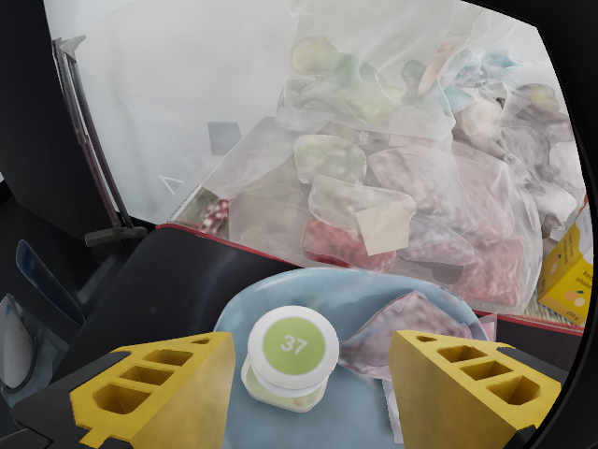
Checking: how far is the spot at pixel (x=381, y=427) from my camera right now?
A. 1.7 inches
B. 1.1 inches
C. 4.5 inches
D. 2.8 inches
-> C. 4.5 inches
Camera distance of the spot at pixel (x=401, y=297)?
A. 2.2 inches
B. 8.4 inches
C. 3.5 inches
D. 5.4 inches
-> D. 5.4 inches
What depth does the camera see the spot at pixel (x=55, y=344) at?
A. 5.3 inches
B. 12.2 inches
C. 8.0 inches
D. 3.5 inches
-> B. 12.2 inches
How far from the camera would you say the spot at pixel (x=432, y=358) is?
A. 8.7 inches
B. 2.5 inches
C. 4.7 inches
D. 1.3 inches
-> B. 2.5 inches
